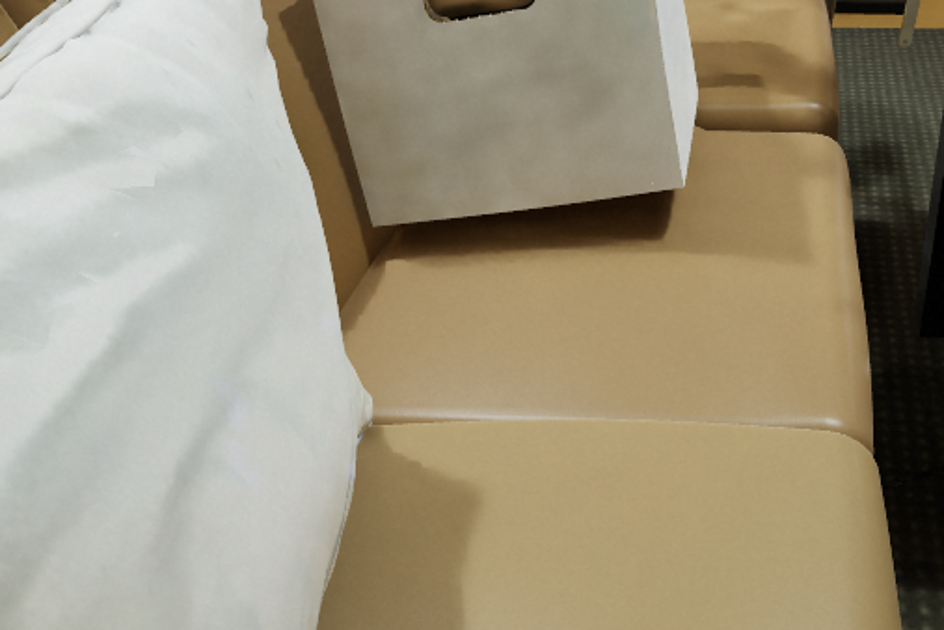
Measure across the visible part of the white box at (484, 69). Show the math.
Real size ≈ 36.6 cm
Edge pixels: (339, 98), (688, 29)
Size in pixels = √((688 - 339)² + (98 - 29)²) = 356 px
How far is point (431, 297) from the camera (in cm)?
98.4
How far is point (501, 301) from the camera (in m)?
0.961
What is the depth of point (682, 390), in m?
0.826
